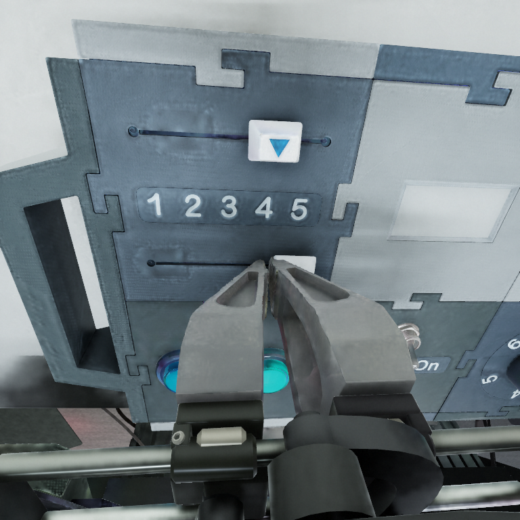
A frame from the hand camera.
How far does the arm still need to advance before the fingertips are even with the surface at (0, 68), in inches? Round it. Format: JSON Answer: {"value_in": 4}
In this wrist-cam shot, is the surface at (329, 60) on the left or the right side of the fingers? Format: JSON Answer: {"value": "right"}
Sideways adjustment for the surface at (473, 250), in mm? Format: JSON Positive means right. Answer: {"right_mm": 102}
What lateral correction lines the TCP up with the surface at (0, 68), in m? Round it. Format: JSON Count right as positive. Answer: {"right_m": -0.14}
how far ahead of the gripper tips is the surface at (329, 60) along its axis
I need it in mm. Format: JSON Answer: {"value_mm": 7}
